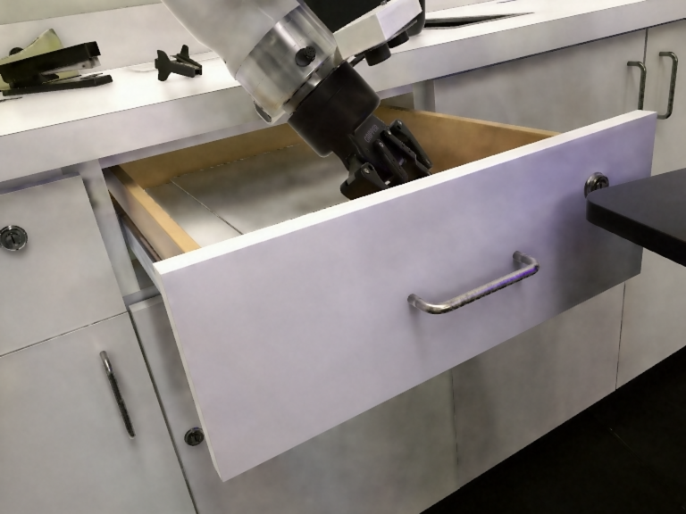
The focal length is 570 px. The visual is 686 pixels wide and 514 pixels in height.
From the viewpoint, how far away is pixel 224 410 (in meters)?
0.353

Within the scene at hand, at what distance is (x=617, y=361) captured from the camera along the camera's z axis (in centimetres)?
116.2

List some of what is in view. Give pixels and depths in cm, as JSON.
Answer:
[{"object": "black stapler", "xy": [30, 71], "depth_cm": 80.0}, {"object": "black staple remover", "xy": [182, 64], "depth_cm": 70.3}]

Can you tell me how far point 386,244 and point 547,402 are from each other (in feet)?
2.738

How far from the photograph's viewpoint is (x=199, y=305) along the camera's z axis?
32.2 cm

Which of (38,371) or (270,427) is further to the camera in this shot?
(38,371)

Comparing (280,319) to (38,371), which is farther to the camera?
(38,371)

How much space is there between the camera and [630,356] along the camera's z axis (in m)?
1.180

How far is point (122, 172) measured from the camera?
62.1 centimetres

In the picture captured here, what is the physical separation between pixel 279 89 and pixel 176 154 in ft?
1.220

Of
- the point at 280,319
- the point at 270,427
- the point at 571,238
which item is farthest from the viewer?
the point at 571,238

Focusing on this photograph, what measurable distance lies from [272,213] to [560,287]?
29.0 centimetres

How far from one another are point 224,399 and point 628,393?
125.5 cm

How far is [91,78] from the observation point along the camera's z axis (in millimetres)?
771

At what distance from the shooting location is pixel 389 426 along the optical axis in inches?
34.67

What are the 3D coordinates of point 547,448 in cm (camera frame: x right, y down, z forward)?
(43.6, 40.9, 121.7)

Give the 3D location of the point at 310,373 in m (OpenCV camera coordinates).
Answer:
(-0.022, 0.077, 0.378)

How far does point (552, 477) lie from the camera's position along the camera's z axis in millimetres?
1146
